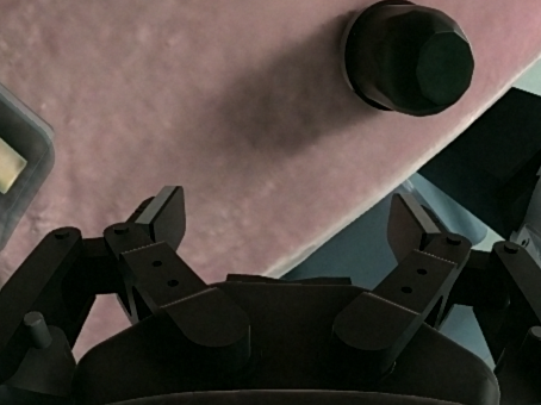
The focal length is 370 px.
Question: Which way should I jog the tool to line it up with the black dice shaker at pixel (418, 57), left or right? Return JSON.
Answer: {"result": "right"}

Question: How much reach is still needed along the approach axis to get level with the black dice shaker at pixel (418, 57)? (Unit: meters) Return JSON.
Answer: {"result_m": 0.06}

